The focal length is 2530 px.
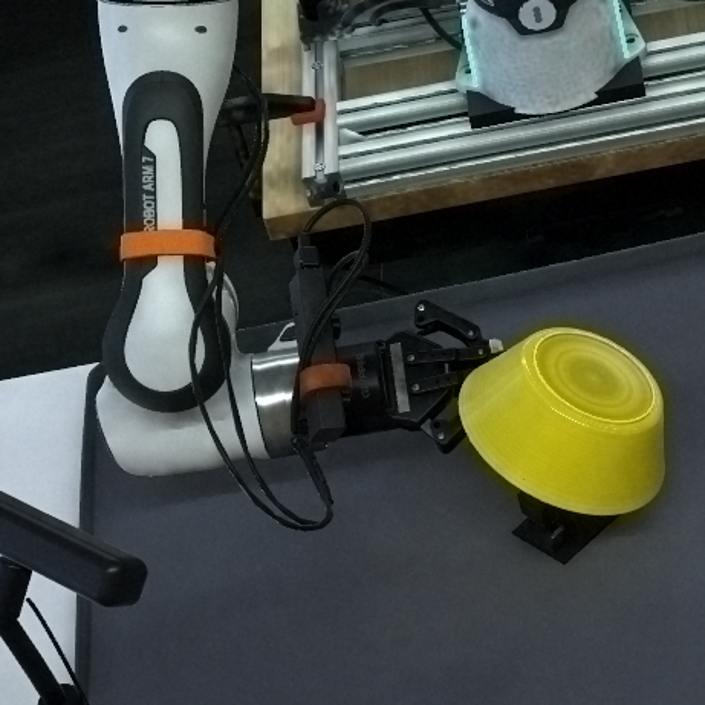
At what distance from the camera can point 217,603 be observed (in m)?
2.097

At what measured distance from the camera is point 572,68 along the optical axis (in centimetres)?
240.4

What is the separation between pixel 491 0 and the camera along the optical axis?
7.759ft

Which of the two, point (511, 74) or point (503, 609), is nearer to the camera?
point (503, 609)

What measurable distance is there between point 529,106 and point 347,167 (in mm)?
185

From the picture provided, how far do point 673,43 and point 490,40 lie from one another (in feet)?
0.645

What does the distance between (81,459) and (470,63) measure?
55.8 centimetres

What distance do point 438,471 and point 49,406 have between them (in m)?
0.399

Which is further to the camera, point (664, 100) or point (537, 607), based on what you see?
point (664, 100)

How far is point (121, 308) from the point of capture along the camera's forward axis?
76.68 inches

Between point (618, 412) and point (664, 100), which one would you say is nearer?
point (618, 412)

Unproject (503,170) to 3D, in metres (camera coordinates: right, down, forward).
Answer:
(0.147, -0.177, 2.459)

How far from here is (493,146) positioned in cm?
243.4

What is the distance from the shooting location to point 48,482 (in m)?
2.258

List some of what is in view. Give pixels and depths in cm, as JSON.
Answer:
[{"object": "yellow bowl", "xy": [575, 384], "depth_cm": 196.1}]

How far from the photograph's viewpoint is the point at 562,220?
2.509 meters

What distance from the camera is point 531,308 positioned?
7.477 feet

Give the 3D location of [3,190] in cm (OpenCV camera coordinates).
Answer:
(-53.3, -24.8, 388.9)
